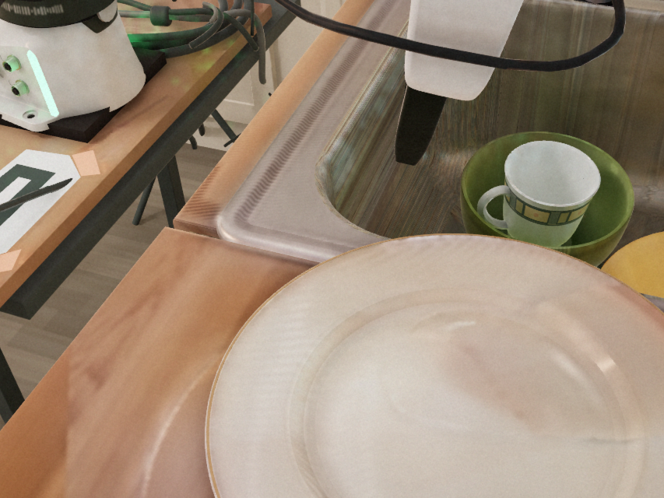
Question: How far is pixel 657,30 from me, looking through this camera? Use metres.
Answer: about 0.793 meters

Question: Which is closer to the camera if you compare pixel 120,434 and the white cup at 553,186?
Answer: pixel 120,434

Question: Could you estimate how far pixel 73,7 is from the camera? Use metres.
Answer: about 0.869 meters

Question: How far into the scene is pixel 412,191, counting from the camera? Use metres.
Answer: about 0.881 meters

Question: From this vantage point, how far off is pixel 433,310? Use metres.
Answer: about 0.518 meters

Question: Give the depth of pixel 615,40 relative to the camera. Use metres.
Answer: about 0.365 meters

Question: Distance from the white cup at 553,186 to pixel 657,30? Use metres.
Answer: about 0.168 meters

